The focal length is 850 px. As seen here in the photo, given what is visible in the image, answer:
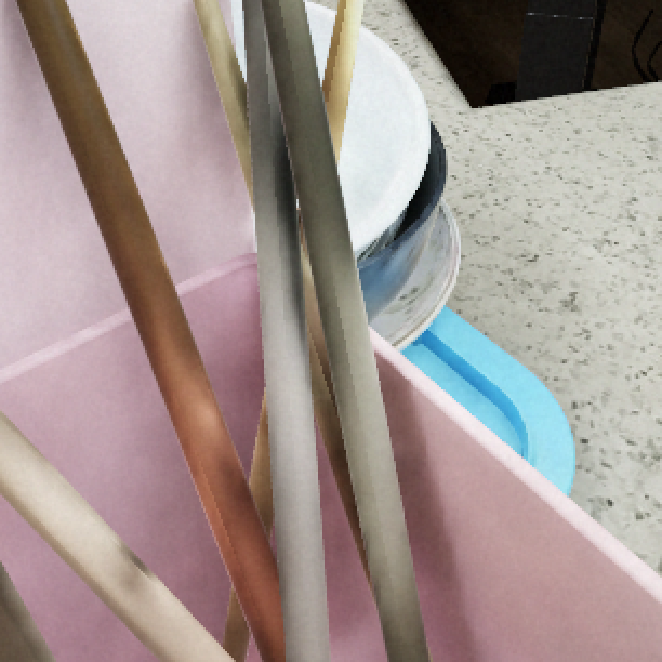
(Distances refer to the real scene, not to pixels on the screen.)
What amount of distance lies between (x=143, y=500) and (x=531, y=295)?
25.7 centimetres

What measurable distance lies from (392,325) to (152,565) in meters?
0.194

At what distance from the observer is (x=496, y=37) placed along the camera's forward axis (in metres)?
2.387

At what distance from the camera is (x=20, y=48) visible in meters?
0.097

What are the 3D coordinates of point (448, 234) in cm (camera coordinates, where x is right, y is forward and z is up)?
(4.9, 36.2, 4.1)

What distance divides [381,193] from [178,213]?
20.2 centimetres

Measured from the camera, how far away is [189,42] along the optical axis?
0.366 feet

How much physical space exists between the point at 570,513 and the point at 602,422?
23.8 cm

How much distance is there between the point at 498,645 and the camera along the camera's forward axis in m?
0.142

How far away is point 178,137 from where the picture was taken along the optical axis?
4.71 inches

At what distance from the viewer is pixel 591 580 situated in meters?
0.109

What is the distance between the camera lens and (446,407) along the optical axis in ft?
0.388

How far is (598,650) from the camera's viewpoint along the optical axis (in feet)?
0.381

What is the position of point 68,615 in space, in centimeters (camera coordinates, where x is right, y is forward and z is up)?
(-5.1, 16.7, -5.5)

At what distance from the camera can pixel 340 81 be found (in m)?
0.110

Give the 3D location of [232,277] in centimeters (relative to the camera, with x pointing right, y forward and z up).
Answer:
(-1.7, 14.1, 0.9)

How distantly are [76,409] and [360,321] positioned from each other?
52 mm

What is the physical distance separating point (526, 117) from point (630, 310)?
0.158 m
